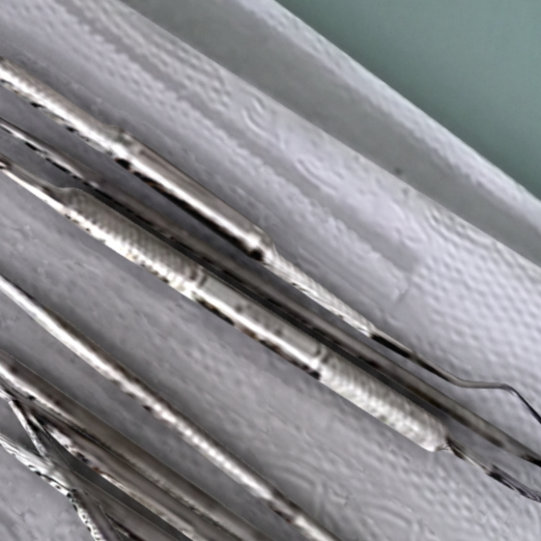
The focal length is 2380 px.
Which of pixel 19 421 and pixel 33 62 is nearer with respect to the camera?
pixel 19 421

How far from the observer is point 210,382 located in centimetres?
44.1

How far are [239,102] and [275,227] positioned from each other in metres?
0.03

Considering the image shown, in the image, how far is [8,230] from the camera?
43.4 centimetres

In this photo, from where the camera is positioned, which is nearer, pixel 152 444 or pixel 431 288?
pixel 152 444

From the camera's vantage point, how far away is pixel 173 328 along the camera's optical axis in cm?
44.3

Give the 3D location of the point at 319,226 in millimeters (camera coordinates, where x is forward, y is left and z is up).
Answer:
(471, -10, 9)

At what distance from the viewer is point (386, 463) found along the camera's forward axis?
45.3 centimetres

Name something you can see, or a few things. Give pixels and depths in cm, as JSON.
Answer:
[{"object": "metal dental instrument", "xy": [142, 486], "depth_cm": 41.9}, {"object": "steel scaler", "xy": [25, 455], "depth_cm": 41.1}, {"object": "steel dental instrument", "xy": [315, 356], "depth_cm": 44.8}]

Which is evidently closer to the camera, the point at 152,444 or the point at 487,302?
the point at 152,444

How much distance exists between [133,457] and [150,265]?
39 millimetres

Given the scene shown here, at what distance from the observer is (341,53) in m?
0.50

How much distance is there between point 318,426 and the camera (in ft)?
1.47

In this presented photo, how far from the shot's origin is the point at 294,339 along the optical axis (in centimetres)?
44.7

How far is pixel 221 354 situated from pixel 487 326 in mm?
64

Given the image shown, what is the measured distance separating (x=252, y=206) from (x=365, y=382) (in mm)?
42

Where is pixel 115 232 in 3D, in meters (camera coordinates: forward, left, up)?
(0.438, 0.029, 0.007)

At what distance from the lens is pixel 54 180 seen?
44.4 cm
